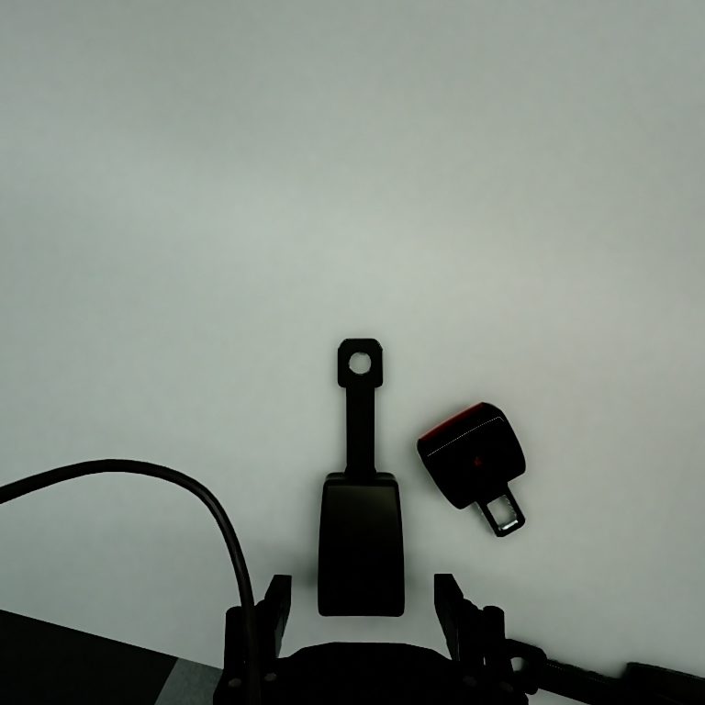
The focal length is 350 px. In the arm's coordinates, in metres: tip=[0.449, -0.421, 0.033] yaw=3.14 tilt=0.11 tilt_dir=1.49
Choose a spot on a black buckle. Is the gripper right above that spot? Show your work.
Black buckle: at (459, 464)
Where the gripper would land: (361, 561)
Error right in the image ≈ 0.053 m
Error up in the image ≈ 0.054 m
Image right, in the arm's axes = (cos(yaw), sin(yaw)) = (cos(3.14), sin(3.14)) = (-1.000, 0.002)
Image up, in the arm's axes = (-sin(yaw), cos(yaw)) = (-0.002, -1.000)
Move = error right × image right + error up × image up = 0.053 × (-1.000, 0.002) + 0.054 × (-0.002, -1.000) = (-0.053, -0.054) m
Goal = tip + move = (0.449, -0.421) + (-0.053, -0.054) = (0.396, -0.475) m
Distance to move = √((-0.053)² + (-0.054)²) = 0.076 m
Lined up (within 0.02 m)? 0.076 ≥ 0.02, so no
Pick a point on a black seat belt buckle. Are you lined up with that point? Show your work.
Black seat belt buckle: at (366, 511)
Where the gripper would land: (361, 561)
Error right in the image ≈ 0.003 m
Error up in the image ≈ 0.025 m
Image right, in the arm's axes = (cos(yaw), sin(yaw)) = (cos(3.14), sin(3.14)) = (-1.000, 0.002)
Image up, in the arm's axes = (-sin(yaw), cos(yaw)) = (-0.002, -1.000)
Move = error right × image right + error up × image up = 0.003 × (-1.000, 0.002) + 0.025 × (-0.002, -1.000) = (-0.003, -0.025) m
Goal = tip + move = (0.449, -0.421) + (-0.003, -0.025) = (0.446, -0.446) m
Distance to move = √((-0.003)² + (-0.025)²) = 0.025 m
Lined up (within 0.02 m)? 0.025 ≥ 0.02, so no
